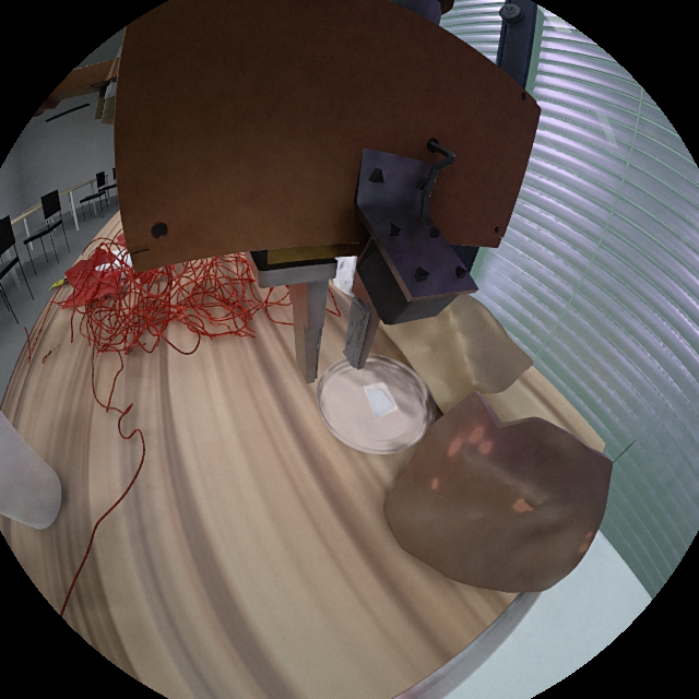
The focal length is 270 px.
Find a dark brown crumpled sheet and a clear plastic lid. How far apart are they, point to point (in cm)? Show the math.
Dark brown crumpled sheet: pixel (513, 510), depth ≈ 10.2 cm
Clear plastic lid: pixel (365, 411), depth ≈ 20.0 cm
Offset across the image ≈ 7.8 cm
Depth offset = 20.0 - 10.2 = 9.8 cm
Total distance = √(offset across the image² + depth offset²) = √(7.8² + 9.8²) = 12.5 cm
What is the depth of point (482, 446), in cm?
11.4
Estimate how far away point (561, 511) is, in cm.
9.1
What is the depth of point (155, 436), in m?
0.152
